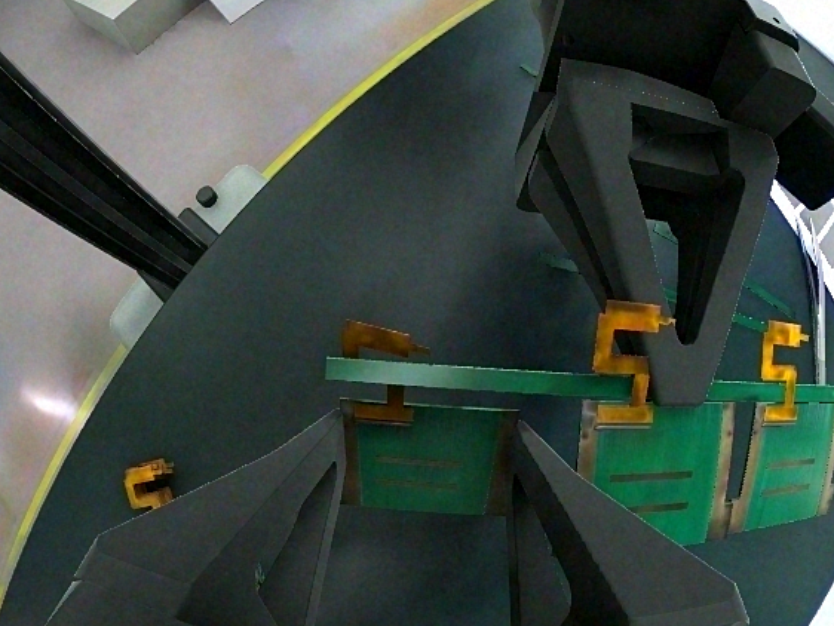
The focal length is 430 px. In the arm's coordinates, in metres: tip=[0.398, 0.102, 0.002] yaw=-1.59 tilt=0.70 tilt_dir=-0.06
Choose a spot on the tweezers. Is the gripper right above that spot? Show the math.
Tweezers: pixel (816, 309)
Where the gripper would land: (425, 427)
Offset right in the picture ≈ 0.231 m
Offset up in the picture ≈ 0.072 m
Picture right, in the arm's axes = (cos(yaw), sin(yaw)) = (cos(-1.59), sin(-1.59)) = (-0.019, -1.000)
Picture up, in the arm's axes = (-sin(yaw), cos(yaw)) = (1.000, -0.019)
Move = offset right × picture right + offset up × picture up = 0.231 × (-0.019, -1.000) + 0.072 × (1.000, -0.019) = (0.068, -0.232) m
Target = tip + move = (0.398, 0.102) + (0.068, -0.232) = (0.466, -0.130) m
Length of the move = √(0.068² + (-0.232)²) = 0.242 m
Lined up (within 0.02 m)? 0.242 ≥ 0.02, so no
